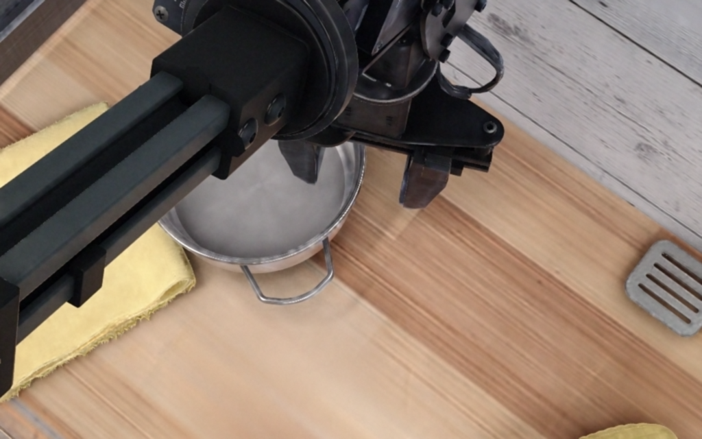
- Which is nearer in depth, point column 666, row 315 or point column 190, row 109? Return JSON.
- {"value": "point column 190, row 109"}
- What's the range from the camera to point column 183, row 291? I need it in millimetres. Return JSON.
- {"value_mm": 562}
- Point column 648, row 273 and point column 9, row 238: which is further from the camera? Return JSON.
- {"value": "point column 648, row 273"}
- At what distance from the camera does point column 616, row 435 appear? I need it in millimetres. Return JSON.
- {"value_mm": 504}
- Where along the depth axis is point column 73, row 329, counting from the camera? I need it in millimetres. Return JSON.
- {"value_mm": 555}
